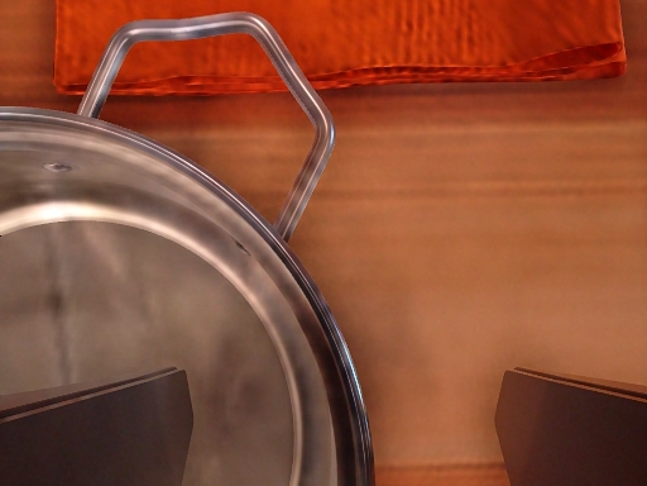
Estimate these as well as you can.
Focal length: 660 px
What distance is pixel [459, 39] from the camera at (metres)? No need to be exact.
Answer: 0.11 m.
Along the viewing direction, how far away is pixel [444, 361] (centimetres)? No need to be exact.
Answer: 11 cm.
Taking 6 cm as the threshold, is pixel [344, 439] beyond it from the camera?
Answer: Yes.
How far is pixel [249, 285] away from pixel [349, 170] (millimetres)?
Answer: 27 mm.
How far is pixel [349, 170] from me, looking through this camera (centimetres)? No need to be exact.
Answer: 12 cm.
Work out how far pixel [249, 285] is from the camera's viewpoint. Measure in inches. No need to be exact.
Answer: 4 in.
